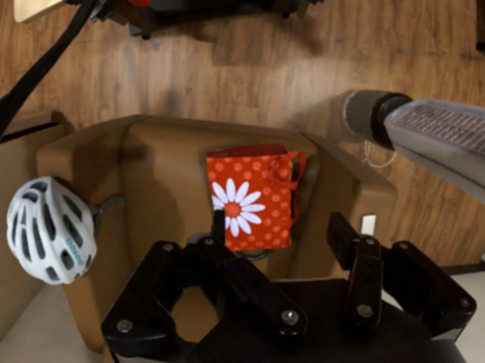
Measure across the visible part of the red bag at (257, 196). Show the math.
Physical size: about 22.4 cm
Opposite edges: (213, 199), (298, 194)
Size in the image = sqrt((298 - 213)^2 + (199 - 194)^2) = 85 px
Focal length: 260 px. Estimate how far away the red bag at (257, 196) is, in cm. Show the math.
Depth = focal length * physical size / size in the image = 260 * 22.4 / 85 = 68.5 cm
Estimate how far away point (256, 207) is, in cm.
66.9
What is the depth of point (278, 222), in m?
0.689
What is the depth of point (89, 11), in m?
0.084
